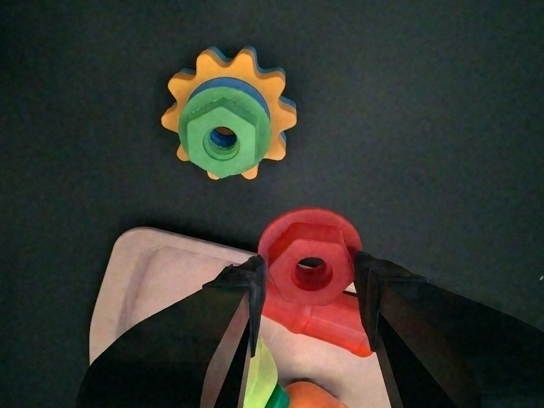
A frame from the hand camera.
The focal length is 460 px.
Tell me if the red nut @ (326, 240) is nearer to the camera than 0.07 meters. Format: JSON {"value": false}
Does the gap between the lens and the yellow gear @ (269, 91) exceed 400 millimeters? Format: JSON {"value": false}
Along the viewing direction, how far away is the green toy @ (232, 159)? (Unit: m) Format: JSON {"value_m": 0.164}
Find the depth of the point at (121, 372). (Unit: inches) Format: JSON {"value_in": 2.9}
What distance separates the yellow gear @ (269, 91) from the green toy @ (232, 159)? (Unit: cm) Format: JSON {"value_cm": 3.4}
